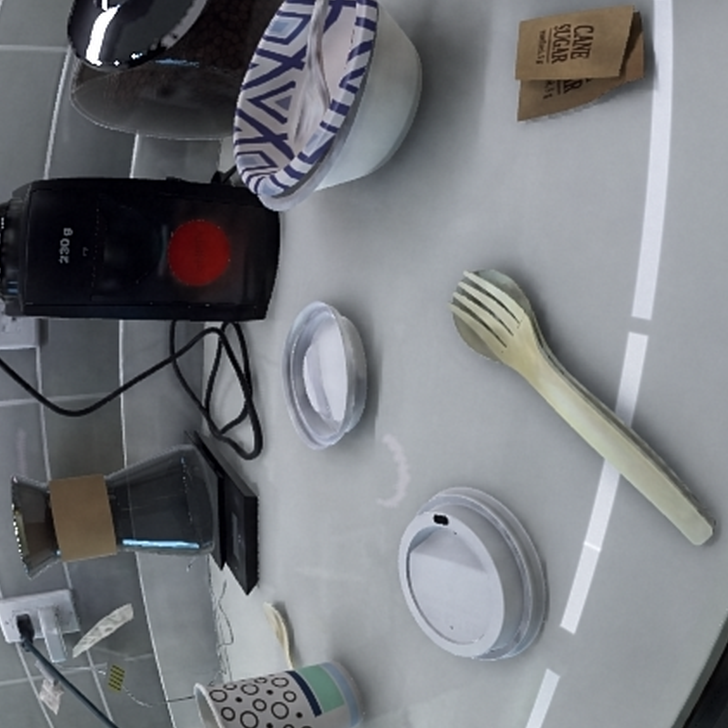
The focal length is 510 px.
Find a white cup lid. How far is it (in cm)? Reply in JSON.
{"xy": [324, 379], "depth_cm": 34.2}
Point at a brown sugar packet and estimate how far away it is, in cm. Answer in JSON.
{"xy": [578, 90], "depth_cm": 17.6}
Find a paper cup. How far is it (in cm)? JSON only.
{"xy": [234, 715], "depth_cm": 28.9}
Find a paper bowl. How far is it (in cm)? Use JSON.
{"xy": [376, 142], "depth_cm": 24.6}
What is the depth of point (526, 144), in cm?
20.3
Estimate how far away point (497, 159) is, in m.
0.217
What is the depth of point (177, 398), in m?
0.569
